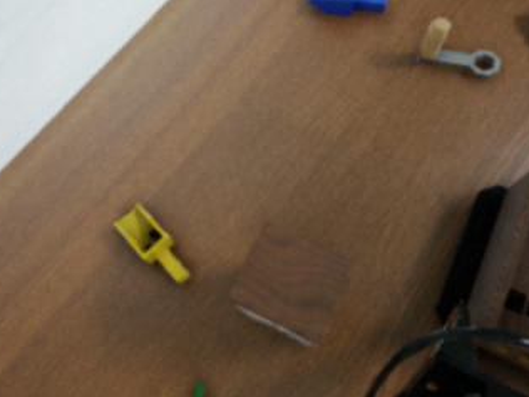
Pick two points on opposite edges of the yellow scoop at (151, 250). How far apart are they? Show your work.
Physical span ≈ 2.9 cm
Edge pixels: (142, 258), (168, 236)
Apparent span = √((168 − 142)² + (258 − 236)²) = 34 px
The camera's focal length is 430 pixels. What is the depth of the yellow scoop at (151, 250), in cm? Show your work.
Distance from the camera = focal length × physical span ÷ apparent span = 430 × 2.9 ÷ 34 = 36.7 cm
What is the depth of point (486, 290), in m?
0.316
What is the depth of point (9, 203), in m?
0.427
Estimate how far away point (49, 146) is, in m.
0.446
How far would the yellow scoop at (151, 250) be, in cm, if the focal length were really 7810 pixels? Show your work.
Distance from the camera = focal length × physical span ÷ apparent span = 7810 × 2.9 ÷ 34 = 666.1 cm
